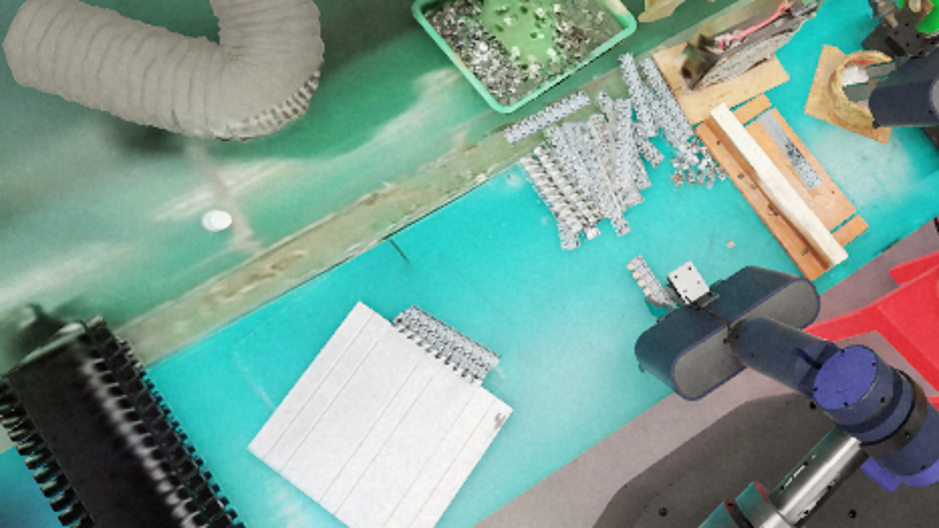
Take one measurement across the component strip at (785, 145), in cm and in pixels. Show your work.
Actual size ≈ 10.3 cm
Endpoints: (762, 115), (816, 185)
Size in the image = √((816 − 762)² + (185 − 115)²) = 88 px
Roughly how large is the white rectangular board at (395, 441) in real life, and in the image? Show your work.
Actual size ≈ 19.5 cm
Endpoints: (304, 373), (459, 489)
Size in the image = √((459 − 304)² + (489 − 373)²) = 194 px
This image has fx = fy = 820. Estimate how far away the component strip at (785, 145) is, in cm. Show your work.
Distance = focal length × actual size / size in the image = 820 × 10.3 / 88 = 96.0 cm
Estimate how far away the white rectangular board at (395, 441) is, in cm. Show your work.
Distance = focal length × actual size / size in the image = 820 × 19.5 / 194 = 82.4 cm
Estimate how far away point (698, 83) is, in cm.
94.7
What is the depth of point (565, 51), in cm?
98.2
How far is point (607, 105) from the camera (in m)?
0.947
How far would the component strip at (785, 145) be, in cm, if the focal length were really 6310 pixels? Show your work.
Distance = focal length × actual size / size in the image = 6310 × 10.3 / 88 = 738.6 cm
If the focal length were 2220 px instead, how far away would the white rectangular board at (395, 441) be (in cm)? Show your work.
Distance = focal length × actual size / size in the image = 2220 × 19.5 / 194 = 223.1 cm
